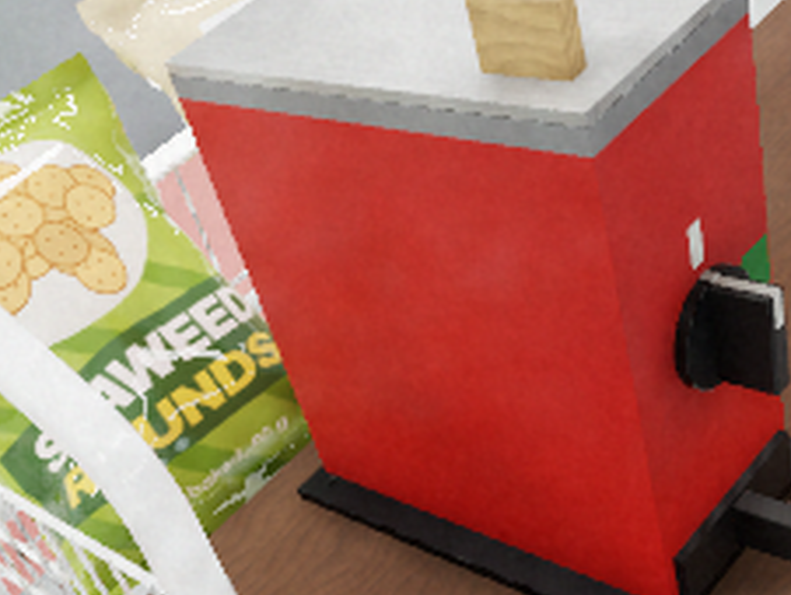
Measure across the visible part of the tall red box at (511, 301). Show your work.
Physical size ≈ 17.6 cm
Edges: (270, 329), (769, 272)
Size in pixels = sqrt((769 - 270)^2 + (329 - 272)^2) = 502 px
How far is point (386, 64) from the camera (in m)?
0.364
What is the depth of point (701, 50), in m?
0.338
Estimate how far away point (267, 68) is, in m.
0.388
